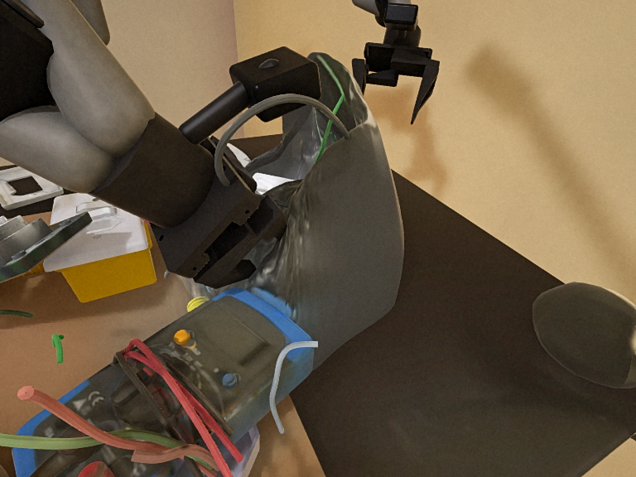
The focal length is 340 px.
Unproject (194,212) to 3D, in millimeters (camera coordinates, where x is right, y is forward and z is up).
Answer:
(-72, 197, 15)

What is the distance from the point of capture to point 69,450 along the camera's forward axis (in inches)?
5.51

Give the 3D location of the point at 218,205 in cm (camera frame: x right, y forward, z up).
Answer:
(-5.6, 18.8, 1.8)

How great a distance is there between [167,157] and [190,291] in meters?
0.150

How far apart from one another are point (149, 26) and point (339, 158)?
6.618 feet

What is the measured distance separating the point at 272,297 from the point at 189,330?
5.5 centimetres

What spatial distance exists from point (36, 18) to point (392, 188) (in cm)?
22.1

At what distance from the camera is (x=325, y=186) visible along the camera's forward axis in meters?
0.228

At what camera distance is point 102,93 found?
0.153 m

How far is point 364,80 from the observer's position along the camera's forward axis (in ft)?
1.808

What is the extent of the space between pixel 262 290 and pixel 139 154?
0.114 m

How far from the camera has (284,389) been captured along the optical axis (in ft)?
0.644

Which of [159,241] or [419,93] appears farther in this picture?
[419,93]

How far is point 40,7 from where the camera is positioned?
143 mm

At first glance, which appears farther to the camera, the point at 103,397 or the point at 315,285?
the point at 315,285

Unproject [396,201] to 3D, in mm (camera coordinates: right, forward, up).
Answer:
(63, 269, 30)

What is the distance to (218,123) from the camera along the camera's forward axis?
0.194 m

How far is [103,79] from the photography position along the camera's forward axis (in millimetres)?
153

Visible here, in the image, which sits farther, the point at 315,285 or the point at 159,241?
the point at 315,285

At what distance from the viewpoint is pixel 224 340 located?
0.200 m

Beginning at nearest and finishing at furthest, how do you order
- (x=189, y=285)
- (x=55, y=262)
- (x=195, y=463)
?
1. (x=195, y=463)
2. (x=55, y=262)
3. (x=189, y=285)

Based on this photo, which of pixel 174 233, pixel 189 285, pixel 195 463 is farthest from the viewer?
pixel 189 285

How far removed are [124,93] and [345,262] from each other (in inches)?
6.49
